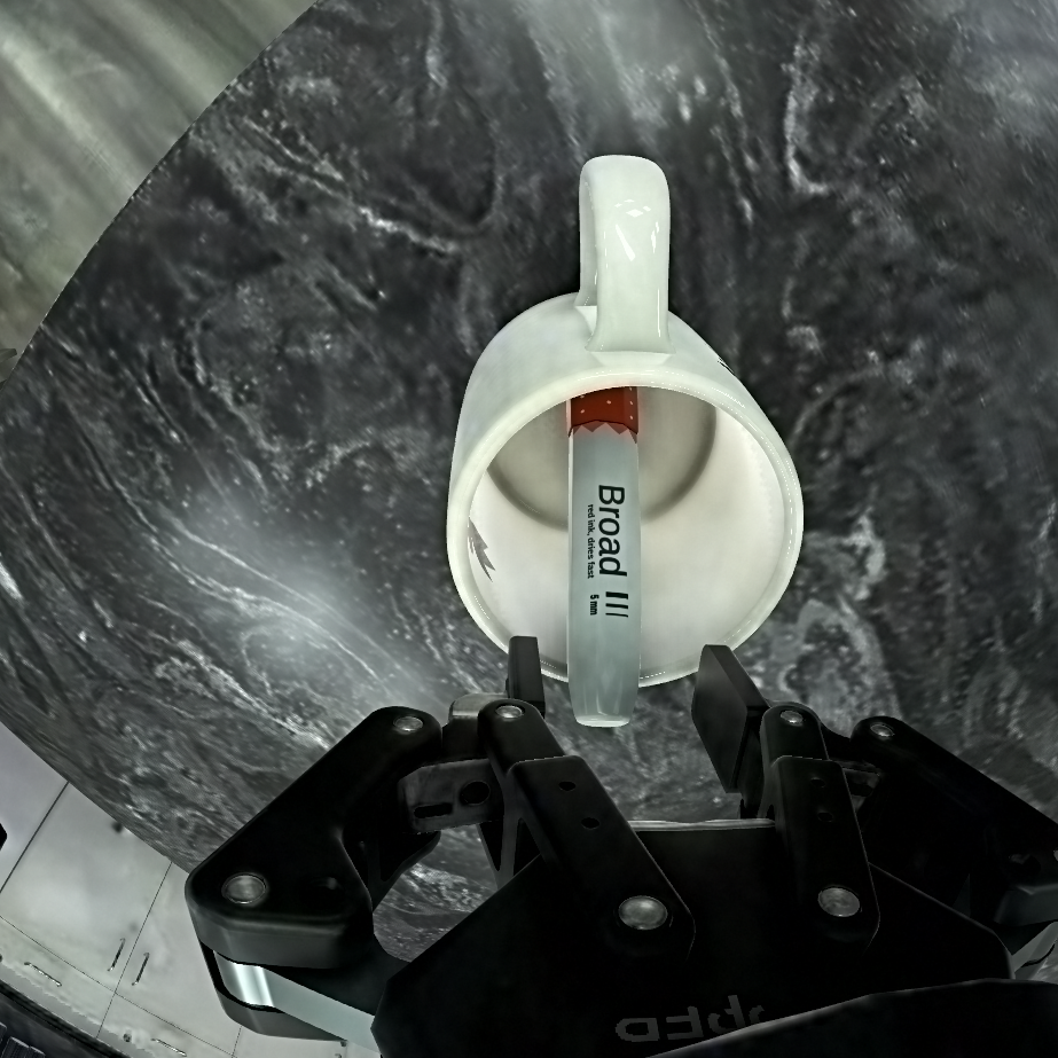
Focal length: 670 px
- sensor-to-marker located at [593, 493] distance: 18.7 cm
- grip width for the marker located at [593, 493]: 2.0 cm
